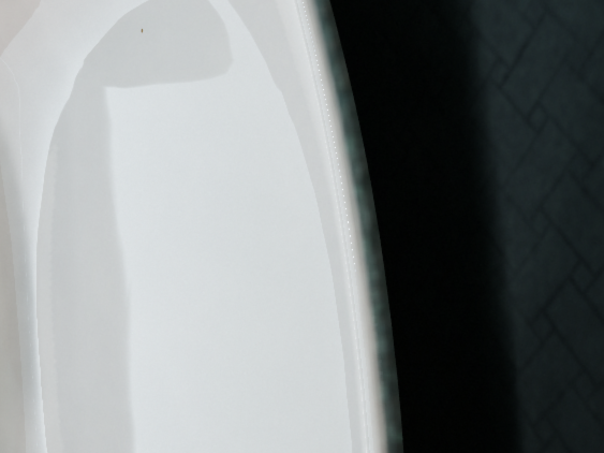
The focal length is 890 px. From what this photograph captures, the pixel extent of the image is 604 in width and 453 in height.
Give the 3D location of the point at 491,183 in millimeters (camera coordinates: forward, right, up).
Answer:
(134, 29, 7)

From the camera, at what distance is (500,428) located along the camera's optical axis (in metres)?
0.134

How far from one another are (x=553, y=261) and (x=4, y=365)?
24.7 centimetres

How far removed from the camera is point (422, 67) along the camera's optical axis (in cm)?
14.6

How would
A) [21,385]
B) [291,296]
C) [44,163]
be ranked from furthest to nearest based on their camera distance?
[21,385] → [44,163] → [291,296]

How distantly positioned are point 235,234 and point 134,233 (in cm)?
5.6

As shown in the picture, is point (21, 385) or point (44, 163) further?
point (21, 385)

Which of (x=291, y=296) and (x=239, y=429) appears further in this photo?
(x=239, y=429)

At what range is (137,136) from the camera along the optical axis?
22.9cm

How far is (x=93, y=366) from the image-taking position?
26.5cm

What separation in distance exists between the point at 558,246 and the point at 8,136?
0.233 meters

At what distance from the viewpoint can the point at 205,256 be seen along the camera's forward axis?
7.82 inches

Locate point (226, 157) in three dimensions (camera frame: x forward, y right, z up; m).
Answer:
(0.188, -0.015, 0.014)

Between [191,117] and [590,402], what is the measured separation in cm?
11.5

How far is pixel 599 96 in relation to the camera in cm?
11.6

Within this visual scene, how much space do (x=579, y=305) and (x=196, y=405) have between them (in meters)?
0.110

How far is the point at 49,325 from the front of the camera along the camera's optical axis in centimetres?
30.0

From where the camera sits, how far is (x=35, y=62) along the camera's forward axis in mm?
285

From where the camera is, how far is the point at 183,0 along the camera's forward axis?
20.1 centimetres

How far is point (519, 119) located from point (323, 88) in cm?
2.9

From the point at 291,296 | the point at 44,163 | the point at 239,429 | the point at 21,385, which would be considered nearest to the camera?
the point at 291,296

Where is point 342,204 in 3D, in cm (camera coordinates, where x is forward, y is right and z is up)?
(12.7, 0.6, 0.3)
